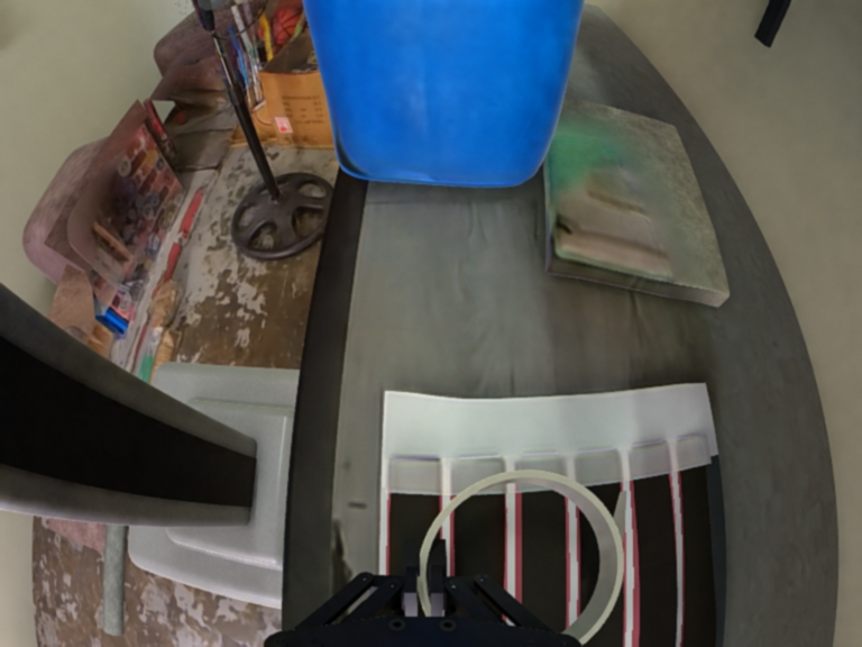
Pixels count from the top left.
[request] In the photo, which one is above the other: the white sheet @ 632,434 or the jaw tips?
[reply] the white sheet @ 632,434
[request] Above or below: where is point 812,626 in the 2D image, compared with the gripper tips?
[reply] below
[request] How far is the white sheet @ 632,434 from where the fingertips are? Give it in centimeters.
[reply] 14.1
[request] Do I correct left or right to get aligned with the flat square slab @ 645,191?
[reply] right
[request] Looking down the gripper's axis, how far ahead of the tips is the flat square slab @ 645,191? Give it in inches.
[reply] 6.0
